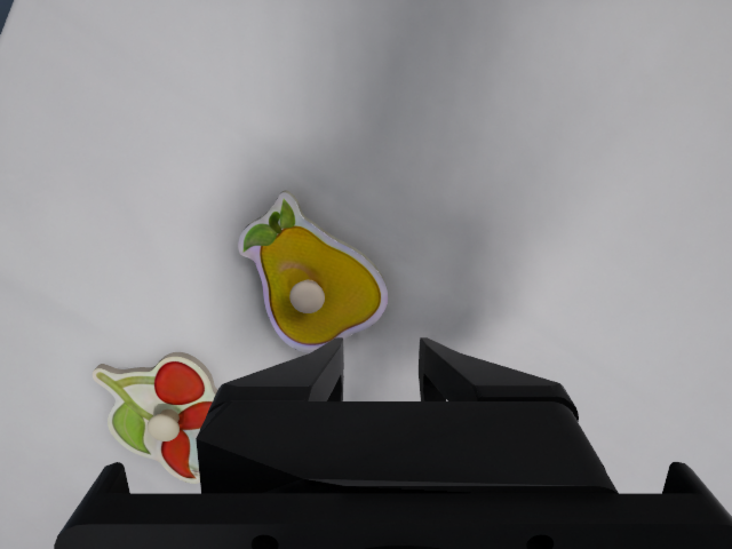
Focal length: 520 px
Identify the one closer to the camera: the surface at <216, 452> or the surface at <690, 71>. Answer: the surface at <216, 452>
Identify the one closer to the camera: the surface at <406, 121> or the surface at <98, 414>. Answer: the surface at <406, 121>
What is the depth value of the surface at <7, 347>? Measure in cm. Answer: 21.7cm
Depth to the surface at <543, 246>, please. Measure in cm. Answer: 20.1cm
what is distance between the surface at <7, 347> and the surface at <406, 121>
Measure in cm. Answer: 18.6cm
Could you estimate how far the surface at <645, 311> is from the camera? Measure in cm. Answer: 21.1cm
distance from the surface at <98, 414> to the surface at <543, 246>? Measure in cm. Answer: 20.1cm
